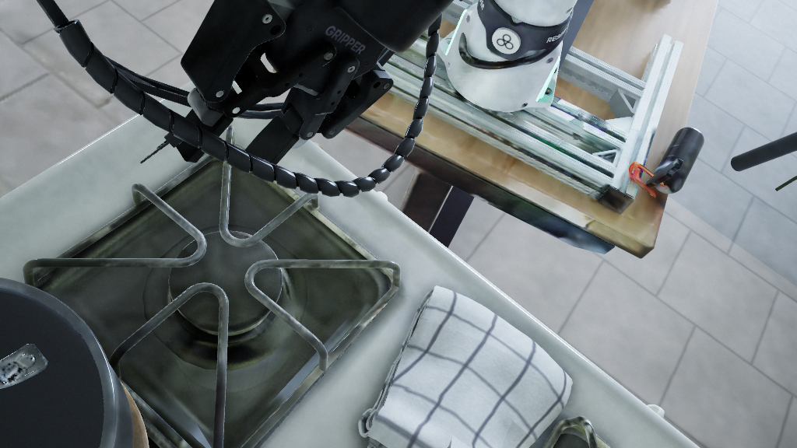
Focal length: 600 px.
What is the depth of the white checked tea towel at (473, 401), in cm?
46.7
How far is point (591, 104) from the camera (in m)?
0.968
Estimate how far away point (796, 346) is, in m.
1.728
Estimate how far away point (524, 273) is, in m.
1.660
